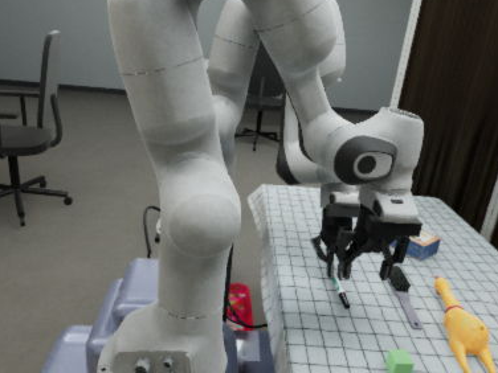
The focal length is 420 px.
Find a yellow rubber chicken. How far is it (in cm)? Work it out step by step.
Location: (464, 337)
Opposite edges: (446, 329), (480, 320)
Size in pixels = √((480 - 446)² + (329 - 320)²) = 35 px
Actual size ≈ 7.0 cm
Distance from the camera = focal length × actual size / size in pixels = 420 × 7.0 / 35 = 84.0 cm
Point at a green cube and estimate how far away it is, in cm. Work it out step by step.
Location: (401, 360)
Opposite edges: (386, 361), (411, 361)
Size in pixels = 411 - 386 = 25 px
Actual size ≈ 4.4 cm
Distance from the camera = focal length × actual size / size in pixels = 420 × 4.4 / 25 = 73.9 cm
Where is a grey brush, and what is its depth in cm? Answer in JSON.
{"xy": [396, 277], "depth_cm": 104.3}
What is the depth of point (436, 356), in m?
0.85
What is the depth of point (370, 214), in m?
0.74
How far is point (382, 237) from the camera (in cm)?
81.3
